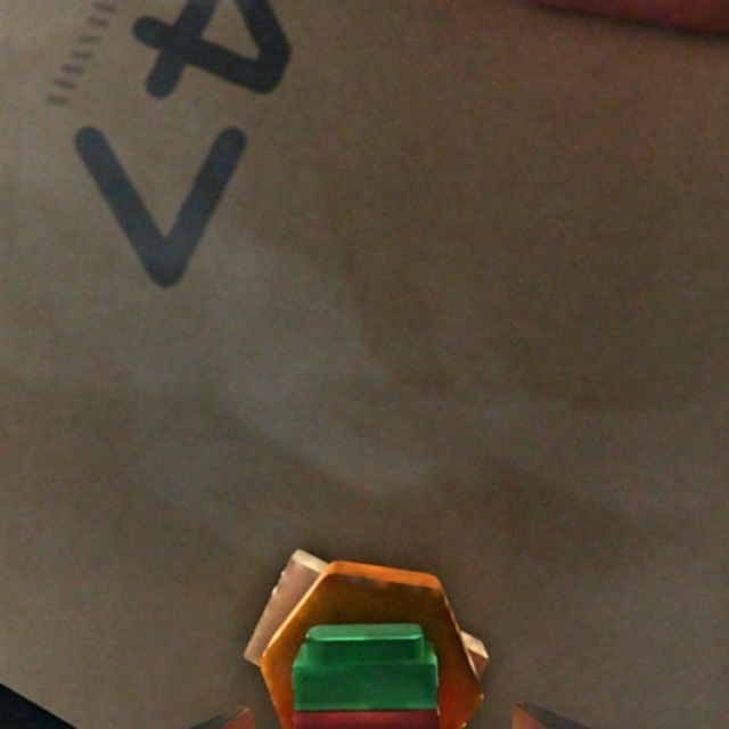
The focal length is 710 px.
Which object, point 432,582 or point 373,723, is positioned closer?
point 373,723

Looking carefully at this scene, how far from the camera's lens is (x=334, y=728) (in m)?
0.153

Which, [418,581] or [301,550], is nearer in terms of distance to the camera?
[418,581]

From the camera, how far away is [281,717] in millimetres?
169

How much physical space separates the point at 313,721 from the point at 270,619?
0.037 metres

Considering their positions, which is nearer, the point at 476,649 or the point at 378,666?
the point at 378,666

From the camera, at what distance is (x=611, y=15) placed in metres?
0.214

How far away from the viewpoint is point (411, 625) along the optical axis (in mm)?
164

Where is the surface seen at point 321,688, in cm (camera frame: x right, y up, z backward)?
(-0.9, -7.0, -15.3)

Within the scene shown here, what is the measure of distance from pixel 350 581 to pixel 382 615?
11 mm

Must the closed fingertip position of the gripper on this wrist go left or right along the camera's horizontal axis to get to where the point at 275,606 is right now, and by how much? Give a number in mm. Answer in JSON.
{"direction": "left", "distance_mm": 27}

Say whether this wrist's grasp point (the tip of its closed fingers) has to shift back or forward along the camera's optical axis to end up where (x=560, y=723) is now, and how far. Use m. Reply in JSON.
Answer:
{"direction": "back", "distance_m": 0.031}

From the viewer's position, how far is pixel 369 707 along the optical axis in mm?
153

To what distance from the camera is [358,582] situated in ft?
0.560

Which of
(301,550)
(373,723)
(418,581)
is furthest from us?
(301,550)

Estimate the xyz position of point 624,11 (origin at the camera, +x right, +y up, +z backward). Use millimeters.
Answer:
(78, 105, -211)

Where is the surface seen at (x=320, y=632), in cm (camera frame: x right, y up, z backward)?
(-1.0, -6.1, -16.1)

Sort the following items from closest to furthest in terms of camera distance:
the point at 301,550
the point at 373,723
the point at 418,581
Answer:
the point at 373,723 < the point at 418,581 < the point at 301,550

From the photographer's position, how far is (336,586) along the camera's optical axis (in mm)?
171

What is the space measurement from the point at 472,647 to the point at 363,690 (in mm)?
43

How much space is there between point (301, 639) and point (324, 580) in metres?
0.015

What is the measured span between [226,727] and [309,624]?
0.048 meters

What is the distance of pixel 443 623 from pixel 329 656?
29 mm

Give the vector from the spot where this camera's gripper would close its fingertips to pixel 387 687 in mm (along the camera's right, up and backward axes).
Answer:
(1, 5, -5)

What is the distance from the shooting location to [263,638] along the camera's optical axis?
0.608 feet

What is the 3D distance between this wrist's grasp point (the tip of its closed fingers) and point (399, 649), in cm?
1.5

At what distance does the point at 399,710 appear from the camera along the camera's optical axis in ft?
0.502
